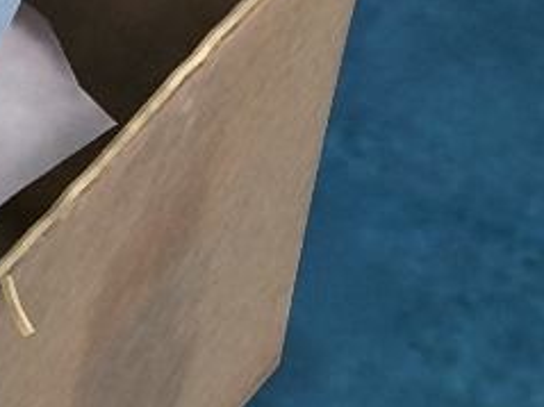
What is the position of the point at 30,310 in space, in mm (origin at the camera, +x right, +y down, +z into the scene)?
(-42, 18, 768)

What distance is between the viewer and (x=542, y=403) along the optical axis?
936 millimetres

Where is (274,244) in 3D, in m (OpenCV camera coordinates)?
(0.000, 0.008, 0.883)

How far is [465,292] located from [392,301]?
1.6 cm

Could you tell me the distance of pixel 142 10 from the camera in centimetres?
87.6

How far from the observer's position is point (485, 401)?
0.934 metres

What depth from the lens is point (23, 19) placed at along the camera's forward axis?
86.7cm

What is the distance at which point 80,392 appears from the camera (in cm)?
82.2

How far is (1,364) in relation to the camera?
0.770 m

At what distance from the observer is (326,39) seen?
0.839 m

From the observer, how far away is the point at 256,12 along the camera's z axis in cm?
79.1

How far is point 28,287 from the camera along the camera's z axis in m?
0.759

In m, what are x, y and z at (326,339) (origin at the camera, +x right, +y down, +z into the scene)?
(0.012, 0.029, 0.939)
